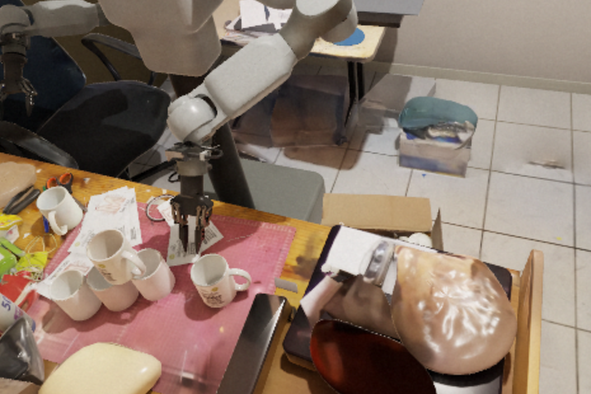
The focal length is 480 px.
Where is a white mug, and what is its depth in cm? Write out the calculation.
Location: (223, 290)
Endpoints: (202, 256), (234, 297)
Span in the image = sqrt((234 - 202)**2 + (297 - 256)**2) = 52 px
Physical span ~ 11.7 cm
Distance from the camera = focal length * physical span / span in the image = 480 * 11.7 / 52 = 108.0 cm
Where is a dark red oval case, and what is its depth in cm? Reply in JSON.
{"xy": [388, 384], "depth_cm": 85.2}
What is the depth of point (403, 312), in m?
0.943
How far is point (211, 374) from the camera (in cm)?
99.0
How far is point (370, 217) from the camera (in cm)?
178.0
